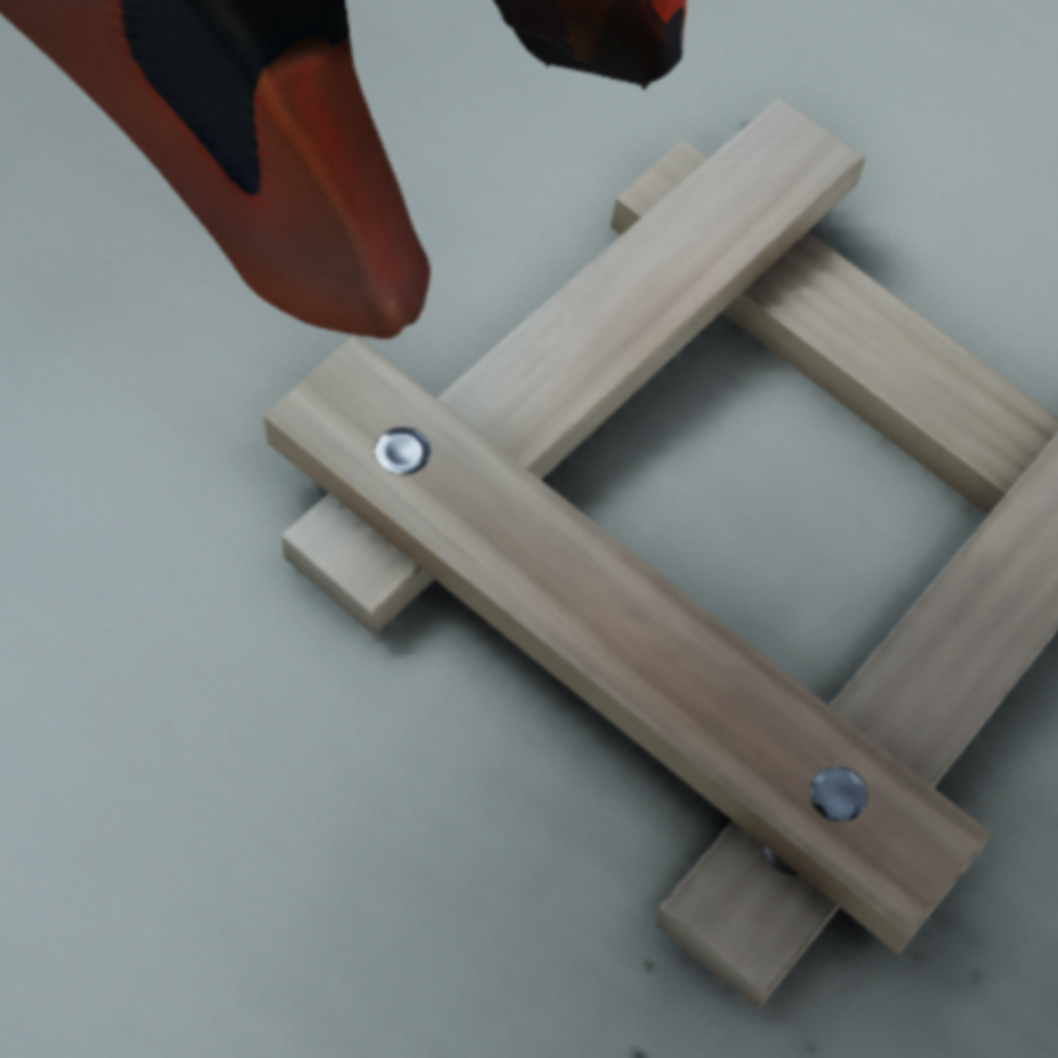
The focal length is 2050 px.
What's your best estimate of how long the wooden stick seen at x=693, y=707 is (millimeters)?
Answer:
110
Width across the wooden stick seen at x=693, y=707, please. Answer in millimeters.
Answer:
19
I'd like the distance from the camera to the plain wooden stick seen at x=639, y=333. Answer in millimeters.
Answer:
299
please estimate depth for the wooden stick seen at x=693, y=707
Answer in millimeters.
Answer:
263
